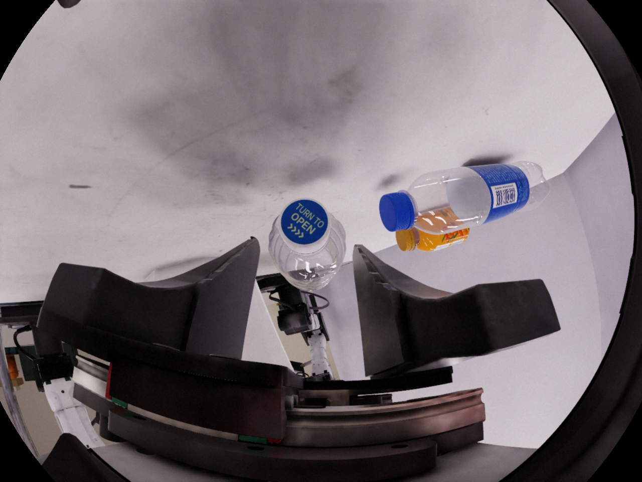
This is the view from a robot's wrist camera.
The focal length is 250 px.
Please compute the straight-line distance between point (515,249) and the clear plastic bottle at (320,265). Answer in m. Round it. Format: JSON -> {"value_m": 0.65}
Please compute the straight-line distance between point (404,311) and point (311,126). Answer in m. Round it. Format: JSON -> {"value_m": 0.09}
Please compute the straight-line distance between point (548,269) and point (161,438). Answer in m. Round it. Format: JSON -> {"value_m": 0.78}
